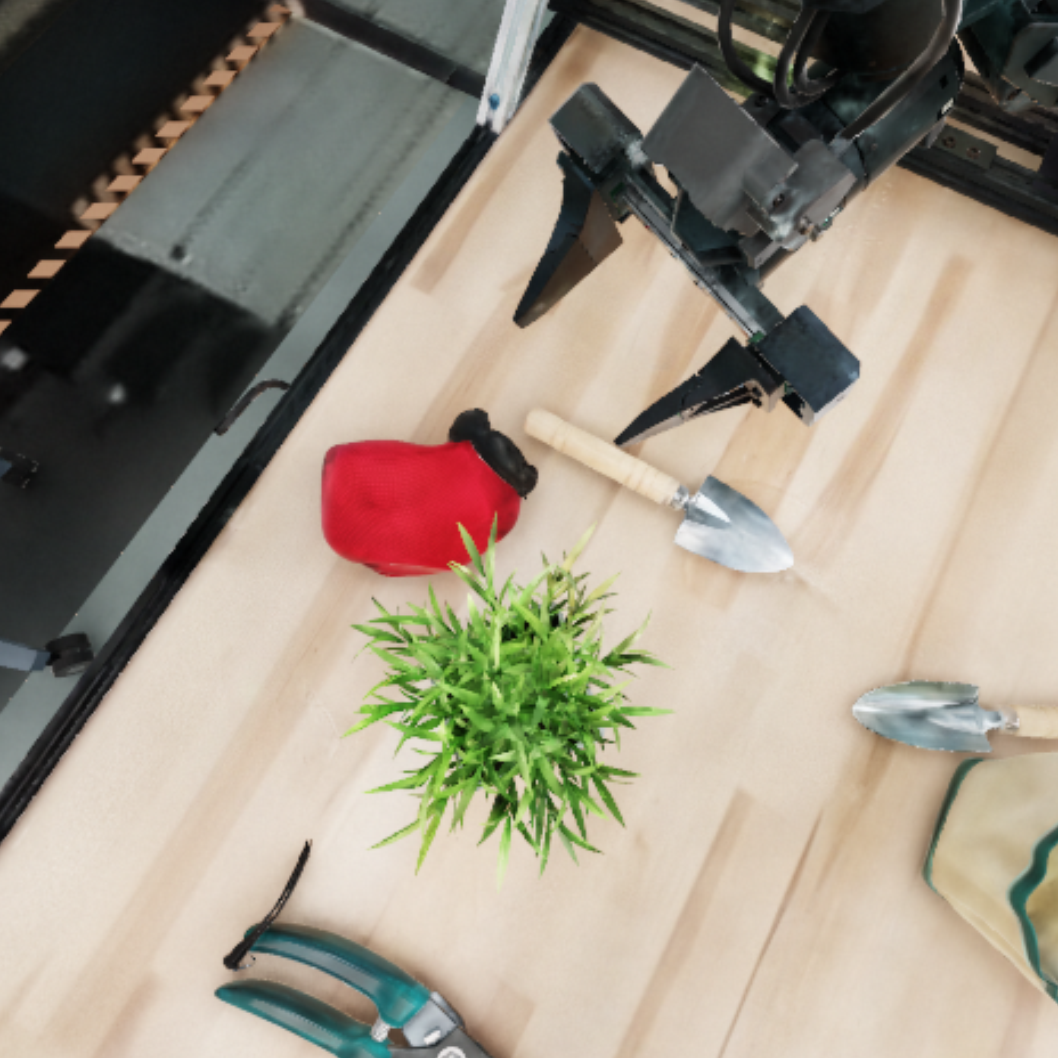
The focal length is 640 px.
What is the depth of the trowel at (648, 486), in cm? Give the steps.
True size: about 17.2 cm
Edge pixels: (524, 425), (793, 559)
Size in the image = sqrt((793 - 524)^2 + (559 - 425)^2) = 301 px
Distance = focal length * true size / size in the image = 640 * 17.2 / 301 = 36.6 cm
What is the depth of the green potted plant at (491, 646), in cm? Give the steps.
True size: about 12.6 cm
Edge pixels: (462, 527), (544, 864)
Size in the image = sqrt((544 - 462)^2 + (864 - 527)^2) = 347 px
Distance = focal length * true size / size in the image = 640 * 12.6 / 347 = 23.2 cm
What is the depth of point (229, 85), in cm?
150.5
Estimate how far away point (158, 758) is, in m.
0.34
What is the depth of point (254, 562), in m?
0.36
